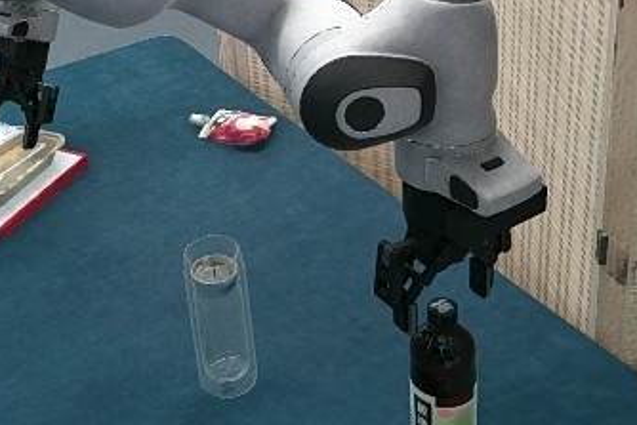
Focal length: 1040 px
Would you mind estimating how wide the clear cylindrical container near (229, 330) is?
~0.07 metres.
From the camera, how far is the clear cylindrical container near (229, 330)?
~1.13 metres.
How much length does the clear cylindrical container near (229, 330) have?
~0.19 metres.
